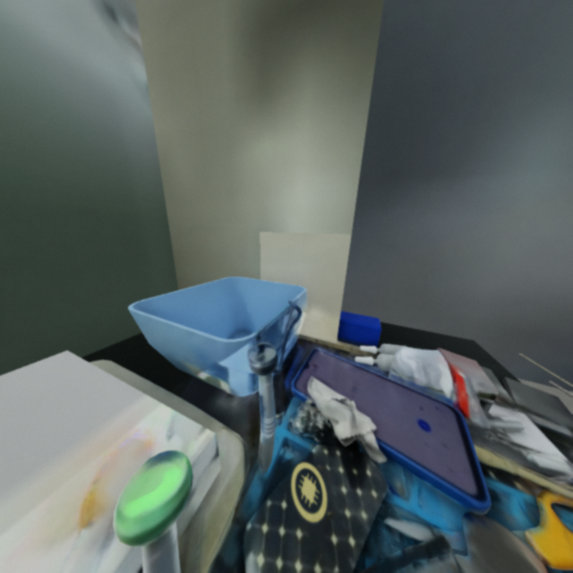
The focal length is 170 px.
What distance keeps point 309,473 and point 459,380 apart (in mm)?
181

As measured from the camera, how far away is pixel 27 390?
102 millimetres

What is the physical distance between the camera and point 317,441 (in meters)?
0.158

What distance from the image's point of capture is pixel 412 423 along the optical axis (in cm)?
15.6

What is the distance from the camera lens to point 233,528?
4.28 inches

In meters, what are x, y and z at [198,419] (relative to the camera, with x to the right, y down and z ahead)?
(-0.068, 0.103, 0.129)

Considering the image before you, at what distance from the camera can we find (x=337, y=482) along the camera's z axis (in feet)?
0.415

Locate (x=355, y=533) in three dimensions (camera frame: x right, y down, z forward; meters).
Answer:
(0.044, 0.156, 0.105)

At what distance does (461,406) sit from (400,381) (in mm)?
53

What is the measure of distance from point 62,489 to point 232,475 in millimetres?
74

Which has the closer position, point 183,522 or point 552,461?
point 183,522

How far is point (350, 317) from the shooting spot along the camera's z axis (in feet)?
1.067

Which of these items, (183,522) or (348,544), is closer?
(183,522)

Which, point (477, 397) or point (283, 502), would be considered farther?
point (477, 397)

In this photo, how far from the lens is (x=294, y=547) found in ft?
0.327

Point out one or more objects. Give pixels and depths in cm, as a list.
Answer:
- blue cased mobile phone (400,432): 14.9 cm
- green capped stick (157,484): 4.6 cm
- small crumpled cloth (352,427): 14.6 cm
- light blue plastic container (222,320): 29.1 cm

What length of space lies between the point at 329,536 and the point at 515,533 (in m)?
0.126

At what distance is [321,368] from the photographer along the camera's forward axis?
21.6 centimetres
